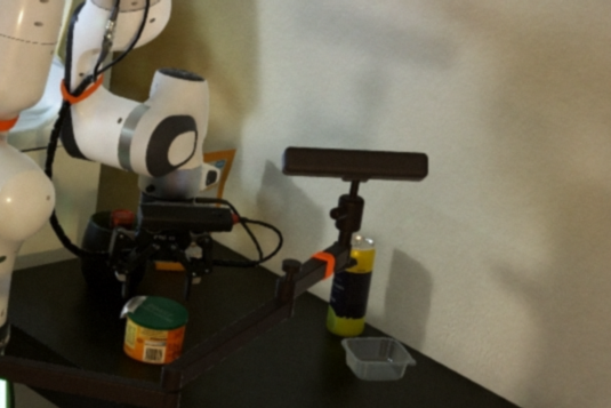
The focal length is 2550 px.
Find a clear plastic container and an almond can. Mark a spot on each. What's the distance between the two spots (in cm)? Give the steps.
Clear plastic container: at (374, 352), depth: about 375.7 cm
Almond can: at (141, 346), depth: about 365.1 cm
Offset across the image: about 34.1 cm
Depth offset = 375.7 - 365.1 = 10.6 cm
Straight-line distance = sqrt(offset across the image^2 + depth offset^2) = sqrt(34.1^2 + 10.6^2) = 35.7 cm
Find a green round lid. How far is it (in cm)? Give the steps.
Pixel: (174, 319)
Edge pixels: (127, 313), (188, 313)
Apparent size = 188 - 127 = 61 px
Physical size: about 9.1 cm
Distance from the camera = focal length * physical size / apparent size = 2550 * 9.1 / 61 = 380.4 cm
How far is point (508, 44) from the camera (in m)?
3.58
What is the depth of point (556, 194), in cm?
355.6
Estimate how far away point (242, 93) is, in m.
4.02
